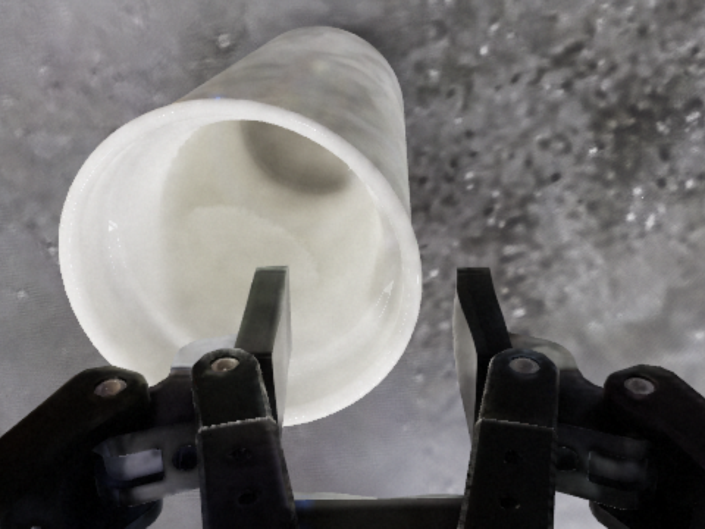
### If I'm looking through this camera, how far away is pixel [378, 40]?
About 32.7 cm.

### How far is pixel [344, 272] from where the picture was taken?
About 26.5 cm.

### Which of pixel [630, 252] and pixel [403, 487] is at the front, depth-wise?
Pixel [630, 252].

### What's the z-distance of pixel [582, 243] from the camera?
About 35.5 cm.

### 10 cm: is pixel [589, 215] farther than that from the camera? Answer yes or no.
Yes.

